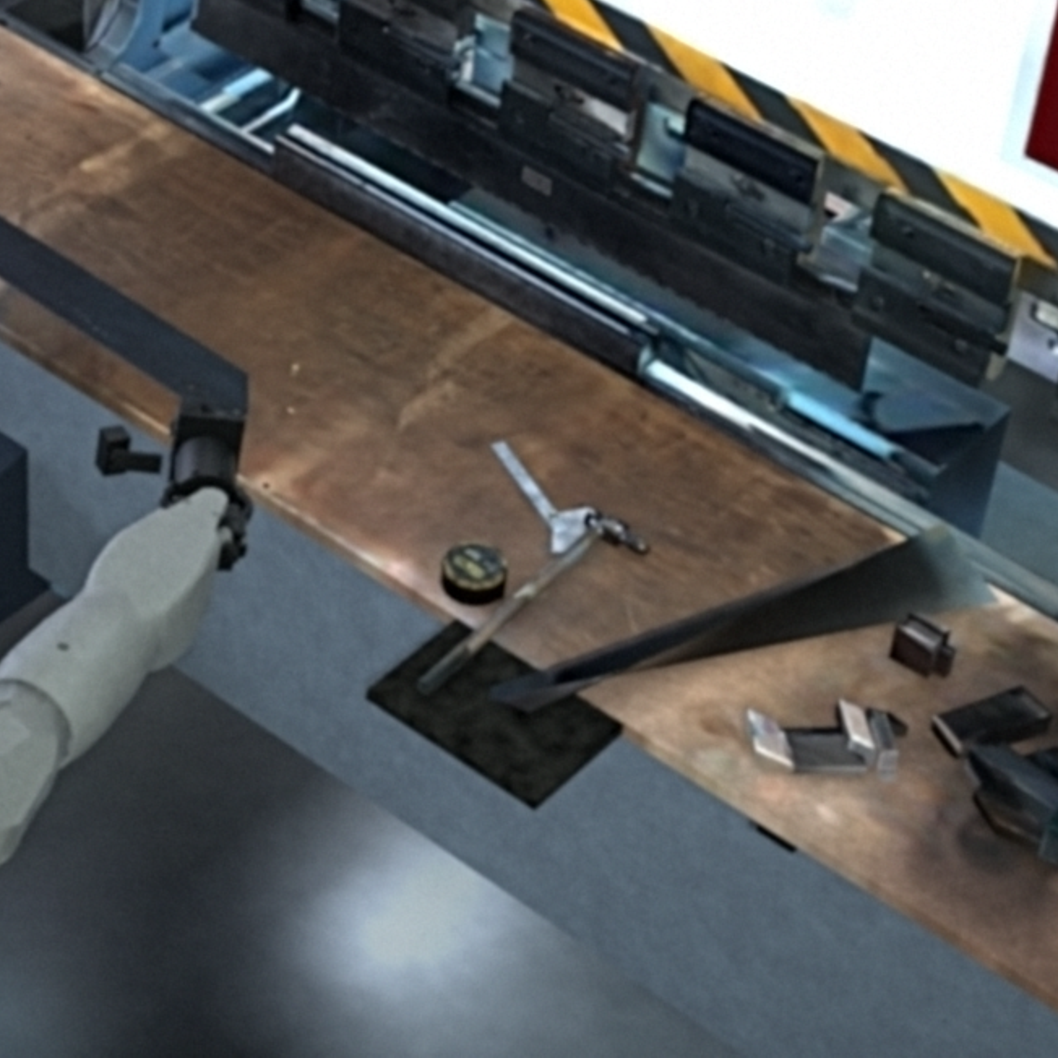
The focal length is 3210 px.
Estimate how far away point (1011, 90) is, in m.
2.88
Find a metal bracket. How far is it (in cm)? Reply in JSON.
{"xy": [851, 744], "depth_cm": 291.4}
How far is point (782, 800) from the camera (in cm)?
287.8
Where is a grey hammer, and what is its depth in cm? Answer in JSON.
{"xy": [602, 526], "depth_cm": 312.9}
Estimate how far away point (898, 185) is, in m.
3.02
